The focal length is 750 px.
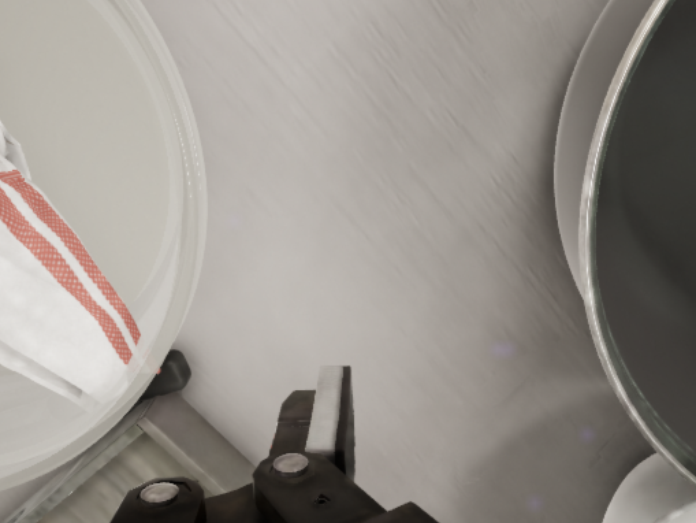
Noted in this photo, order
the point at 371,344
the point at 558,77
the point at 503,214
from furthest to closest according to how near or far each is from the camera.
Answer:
1. the point at 371,344
2. the point at 503,214
3. the point at 558,77

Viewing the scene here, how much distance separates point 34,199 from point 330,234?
13.0cm

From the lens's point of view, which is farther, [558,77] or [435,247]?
[435,247]

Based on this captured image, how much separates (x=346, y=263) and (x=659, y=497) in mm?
175

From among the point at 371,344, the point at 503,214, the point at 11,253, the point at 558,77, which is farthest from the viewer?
the point at 371,344

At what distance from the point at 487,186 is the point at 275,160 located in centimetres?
10.0

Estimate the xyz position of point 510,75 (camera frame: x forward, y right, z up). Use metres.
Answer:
(0.328, 0.072, 0.083)

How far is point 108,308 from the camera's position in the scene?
317 mm

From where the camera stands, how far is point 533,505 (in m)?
0.40

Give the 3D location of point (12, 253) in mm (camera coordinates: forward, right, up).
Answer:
(296, -130, 3)

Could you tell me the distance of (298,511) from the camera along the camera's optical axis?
0.10 metres

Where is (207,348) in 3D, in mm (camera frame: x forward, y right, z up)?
(383, -71, -44)

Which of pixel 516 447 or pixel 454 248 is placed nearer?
pixel 454 248

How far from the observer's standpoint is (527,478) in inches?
15.47

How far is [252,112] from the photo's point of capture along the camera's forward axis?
343 mm

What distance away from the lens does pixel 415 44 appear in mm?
327

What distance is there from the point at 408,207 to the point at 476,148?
4.2cm

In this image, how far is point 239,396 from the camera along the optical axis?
0.39m

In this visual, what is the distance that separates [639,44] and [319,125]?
0.540ft

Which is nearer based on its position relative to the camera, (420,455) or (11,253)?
(11,253)

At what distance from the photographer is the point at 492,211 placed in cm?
34.8

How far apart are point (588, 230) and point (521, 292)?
13.7 cm

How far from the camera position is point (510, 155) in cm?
33.9
